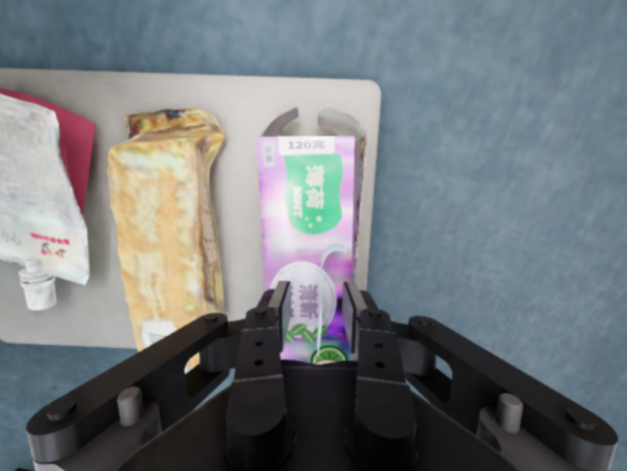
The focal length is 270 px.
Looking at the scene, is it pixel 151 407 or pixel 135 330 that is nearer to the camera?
pixel 151 407

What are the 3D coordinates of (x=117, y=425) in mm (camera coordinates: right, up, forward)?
(-50, -48, 68)

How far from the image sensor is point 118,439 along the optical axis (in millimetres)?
64

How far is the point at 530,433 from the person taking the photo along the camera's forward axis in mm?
67

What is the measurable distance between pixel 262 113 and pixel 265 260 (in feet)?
0.339

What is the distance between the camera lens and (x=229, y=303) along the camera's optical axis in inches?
8.45

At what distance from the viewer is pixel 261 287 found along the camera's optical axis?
0.695ft

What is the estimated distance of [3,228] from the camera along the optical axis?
177 mm

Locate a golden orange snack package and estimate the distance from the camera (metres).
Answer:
[178,162], 0.157 metres

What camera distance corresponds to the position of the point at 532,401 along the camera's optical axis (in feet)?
0.222

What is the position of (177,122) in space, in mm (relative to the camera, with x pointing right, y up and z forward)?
(-88, 73, 175)

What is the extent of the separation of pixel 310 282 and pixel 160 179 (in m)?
0.108

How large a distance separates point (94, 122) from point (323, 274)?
19.3 centimetres

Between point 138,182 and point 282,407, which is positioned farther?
point 138,182

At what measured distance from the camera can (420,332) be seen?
99 mm

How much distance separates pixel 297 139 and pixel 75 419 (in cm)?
13.9

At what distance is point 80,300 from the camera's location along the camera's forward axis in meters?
0.214
